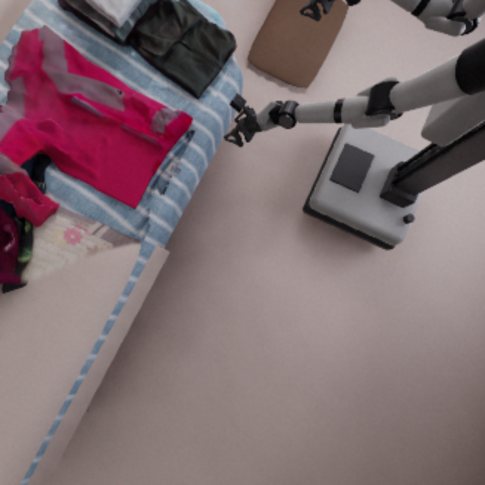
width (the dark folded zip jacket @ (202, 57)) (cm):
34.6
